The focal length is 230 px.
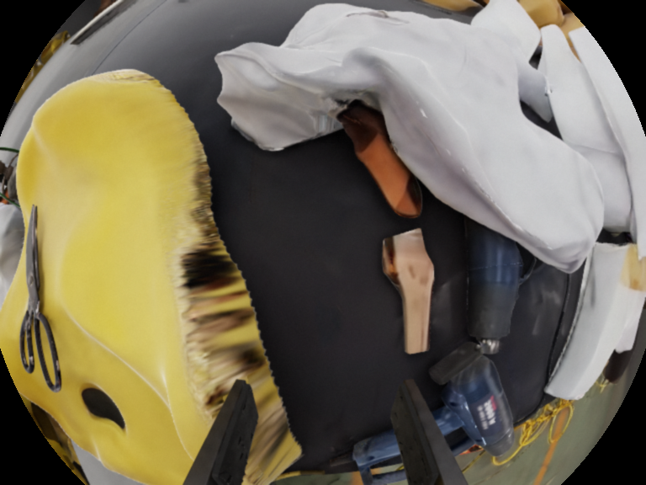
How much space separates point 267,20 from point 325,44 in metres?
0.385

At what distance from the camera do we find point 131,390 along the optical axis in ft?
0.573

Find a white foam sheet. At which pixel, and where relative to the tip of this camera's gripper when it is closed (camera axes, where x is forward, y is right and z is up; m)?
(578, 315), offset (0.177, 0.532, -0.084)

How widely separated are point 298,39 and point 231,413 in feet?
1.559

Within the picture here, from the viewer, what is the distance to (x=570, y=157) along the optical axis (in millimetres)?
204

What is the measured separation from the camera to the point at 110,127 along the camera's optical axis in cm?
16.0

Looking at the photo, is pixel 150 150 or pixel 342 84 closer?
pixel 342 84

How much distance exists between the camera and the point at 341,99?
0.188m

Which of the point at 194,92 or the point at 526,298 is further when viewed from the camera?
the point at 194,92

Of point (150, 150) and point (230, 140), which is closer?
point (150, 150)

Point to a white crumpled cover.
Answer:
(489, 149)

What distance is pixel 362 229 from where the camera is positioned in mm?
287

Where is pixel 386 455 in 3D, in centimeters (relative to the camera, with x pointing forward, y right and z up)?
(19.1, 7.6, -25.6)

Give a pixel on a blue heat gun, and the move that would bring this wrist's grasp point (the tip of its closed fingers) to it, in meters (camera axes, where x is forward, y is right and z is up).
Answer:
(476, 400), offset (0.101, 0.174, -0.111)

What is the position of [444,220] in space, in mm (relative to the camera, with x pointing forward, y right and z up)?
(294, 168, 31)

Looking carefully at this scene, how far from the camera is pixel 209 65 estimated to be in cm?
35.9

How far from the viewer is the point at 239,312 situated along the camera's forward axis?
0.577ft

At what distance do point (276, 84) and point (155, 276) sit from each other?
191mm

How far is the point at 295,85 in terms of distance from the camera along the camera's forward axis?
16.1cm

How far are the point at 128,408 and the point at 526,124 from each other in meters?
0.790
